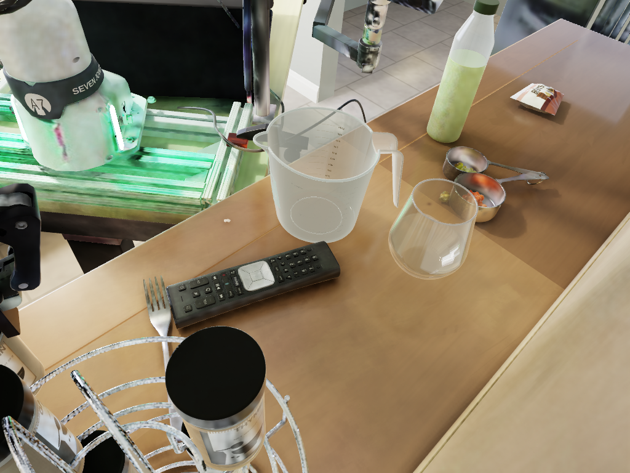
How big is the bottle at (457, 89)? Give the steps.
True size ≈ 19.1 cm
Edge pixels: (440, 142), (482, 14)
Size in pixels = sqrt((482 - 440)^2 + (142 - 14)^2) = 135 px
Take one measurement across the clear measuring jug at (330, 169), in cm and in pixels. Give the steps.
True size ≈ 15.1 cm
Edge pixels: (272, 188), (397, 148)
Size in pixels = sqrt((397 - 272)^2 + (188 - 148)^2) = 131 px
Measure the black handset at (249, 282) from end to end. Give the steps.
True size ≈ 18.9 cm
Edge pixels: (170, 308), (334, 255)
Size in pixels = sqrt((334 - 170)^2 + (308 - 255)^2) = 172 px
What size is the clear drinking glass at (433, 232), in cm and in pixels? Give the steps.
True size ≈ 11.5 cm
Edge pixels: (412, 275), (458, 183)
Size in pixels = sqrt((458 - 412)^2 + (275 - 183)^2) = 103 px
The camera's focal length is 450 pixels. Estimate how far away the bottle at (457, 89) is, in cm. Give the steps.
Distance = focal length * true size / size in pixels = 450 * 19.1 / 135 = 63.7 cm
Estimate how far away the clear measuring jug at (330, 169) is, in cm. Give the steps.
Distance = focal length * true size / size in pixels = 450 * 15.1 / 131 = 51.9 cm
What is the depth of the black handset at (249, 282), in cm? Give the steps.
Distance = focal length * true size / size in pixels = 450 * 18.9 / 172 = 49.4 cm
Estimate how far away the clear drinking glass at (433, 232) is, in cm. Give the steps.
Distance = focal length * true size / size in pixels = 450 * 11.5 / 103 = 50.2 cm
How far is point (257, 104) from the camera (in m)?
0.884
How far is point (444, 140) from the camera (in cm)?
71.9
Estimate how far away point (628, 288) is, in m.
0.231
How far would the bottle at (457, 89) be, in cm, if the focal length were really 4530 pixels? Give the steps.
Distance = focal length * true size / size in pixels = 4530 * 19.1 / 135 = 640.9 cm
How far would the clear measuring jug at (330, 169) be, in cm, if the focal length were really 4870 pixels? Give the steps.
Distance = focal length * true size / size in pixels = 4870 * 15.1 / 131 = 561.4 cm
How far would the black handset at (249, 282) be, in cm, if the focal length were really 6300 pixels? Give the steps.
Distance = focal length * true size / size in pixels = 6300 * 18.9 / 172 = 692.3 cm
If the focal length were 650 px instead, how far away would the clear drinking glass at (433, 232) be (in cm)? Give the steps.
Distance = focal length * true size / size in pixels = 650 * 11.5 / 103 = 72.6 cm
